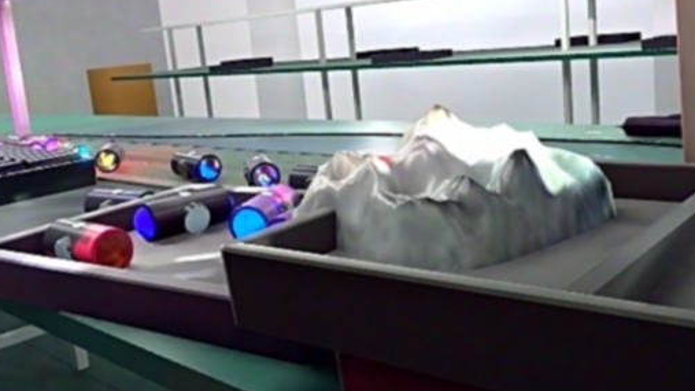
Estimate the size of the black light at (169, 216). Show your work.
Real size ~ 11.1 cm
Opposite edges: (134, 224), (232, 203)
Apparent size = sqrt((232 - 134)**2 + (224 - 203)**2) = 100 px
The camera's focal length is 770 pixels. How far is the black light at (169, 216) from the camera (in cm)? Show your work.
Distance = focal length * real size / apparent size = 770 * 11.1 / 100 = 85.5 cm
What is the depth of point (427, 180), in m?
0.51
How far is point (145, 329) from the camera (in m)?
0.60
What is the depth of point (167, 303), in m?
0.57
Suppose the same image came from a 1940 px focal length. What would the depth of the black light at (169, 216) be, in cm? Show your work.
Distance = focal length * real size / apparent size = 1940 * 11.1 / 100 = 215.3 cm
